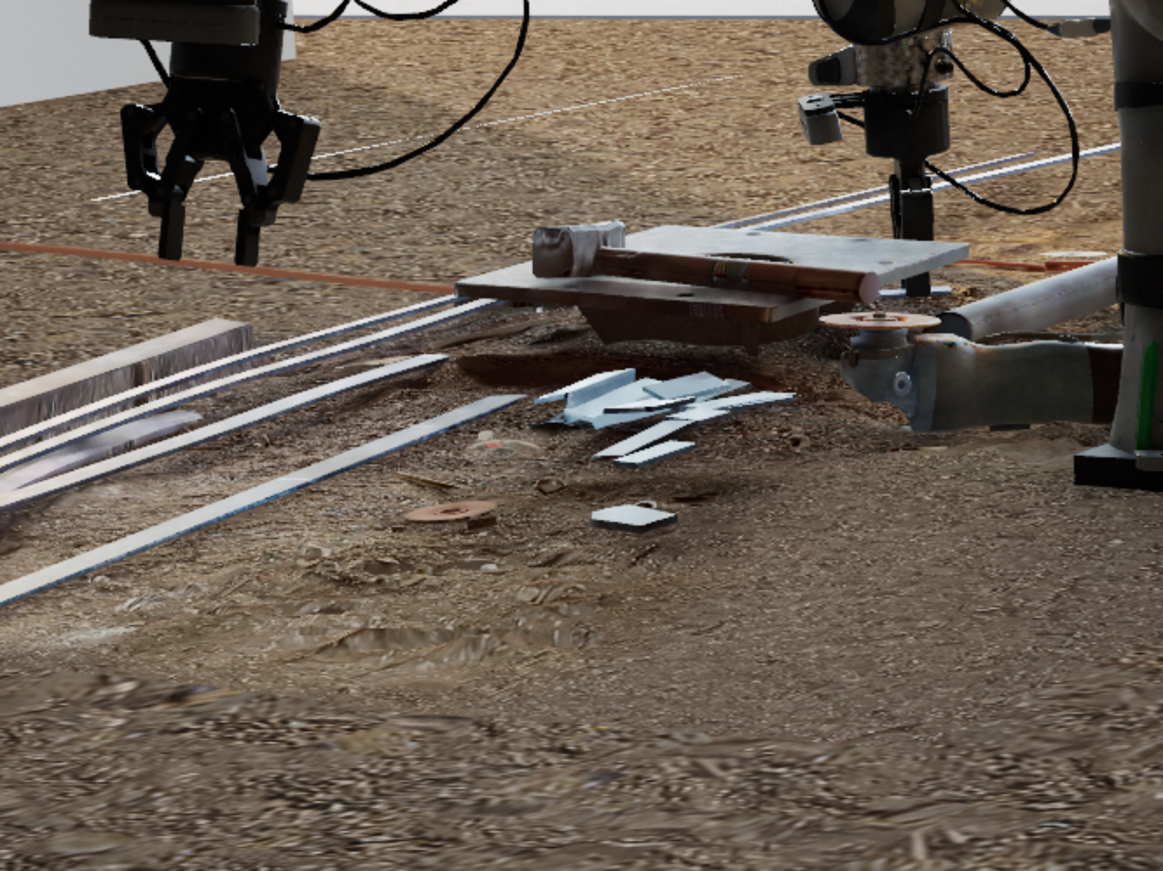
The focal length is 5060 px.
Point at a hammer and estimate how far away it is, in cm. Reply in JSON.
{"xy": [556, 243], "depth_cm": 412.7}
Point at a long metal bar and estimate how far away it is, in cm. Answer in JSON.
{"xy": [44, 426], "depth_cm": 393.4}
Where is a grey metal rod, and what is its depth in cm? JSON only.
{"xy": [65, 569], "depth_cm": 341.2}
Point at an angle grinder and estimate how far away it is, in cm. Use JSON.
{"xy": [928, 383], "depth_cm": 383.1}
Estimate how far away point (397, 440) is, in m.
3.86
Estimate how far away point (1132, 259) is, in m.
3.44
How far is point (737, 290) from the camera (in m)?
4.12
